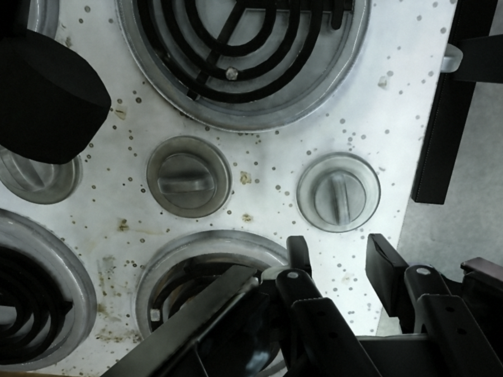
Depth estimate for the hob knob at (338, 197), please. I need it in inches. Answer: It's about 8.2 in away.
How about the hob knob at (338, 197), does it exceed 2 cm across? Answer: yes
